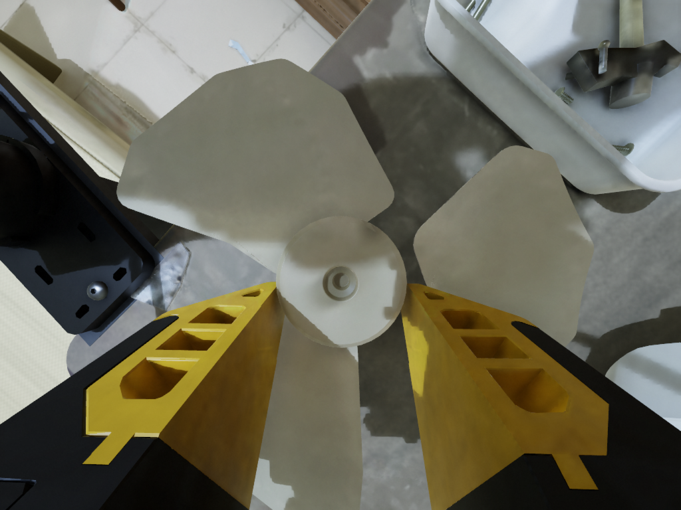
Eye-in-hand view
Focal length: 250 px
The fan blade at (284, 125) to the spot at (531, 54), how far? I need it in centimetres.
roughly 17.3 cm
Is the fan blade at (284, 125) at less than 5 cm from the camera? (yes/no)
no
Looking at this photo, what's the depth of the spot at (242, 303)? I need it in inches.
roughly 3.0 in
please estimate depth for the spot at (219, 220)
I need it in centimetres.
roughly 8.9 cm
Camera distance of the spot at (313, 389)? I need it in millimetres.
roughly 95 mm
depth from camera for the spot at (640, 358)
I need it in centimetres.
roughly 11.8 cm
